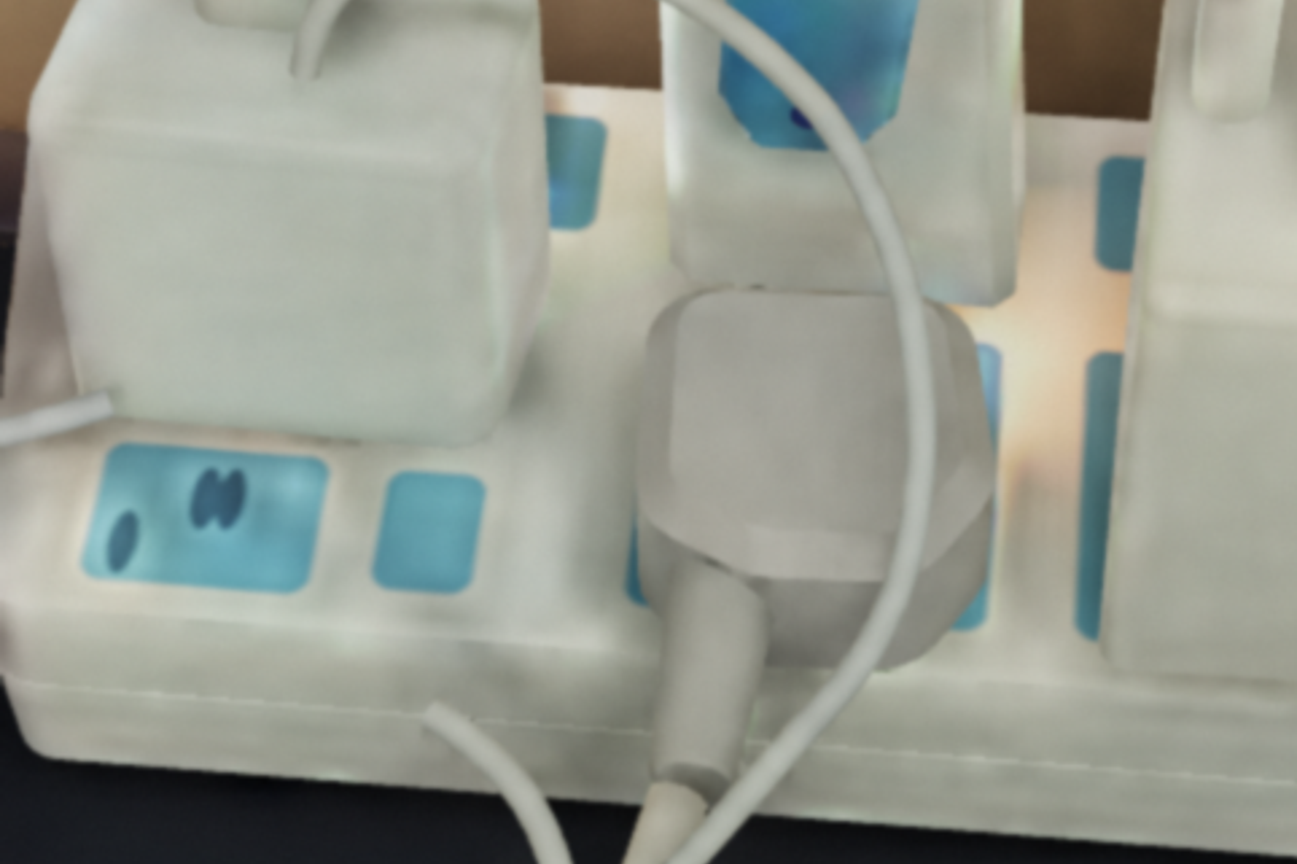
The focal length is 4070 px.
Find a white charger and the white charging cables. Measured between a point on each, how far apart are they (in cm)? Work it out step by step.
White charger: pixel (154, 173), depth ≈ 35.1 cm
White charging cables: pixel (840, 141), depth ≈ 34.2 cm
Difference across the image ≈ 5.9 cm
Depth difference = 35.1 − 34.2 = 0.9 cm
Distance = √(difference across the image² + depth difference²) = √(5.9² + 0.9²) = 6.0 cm
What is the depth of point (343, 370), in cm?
37.0
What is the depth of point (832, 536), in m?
0.353
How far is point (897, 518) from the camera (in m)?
0.354
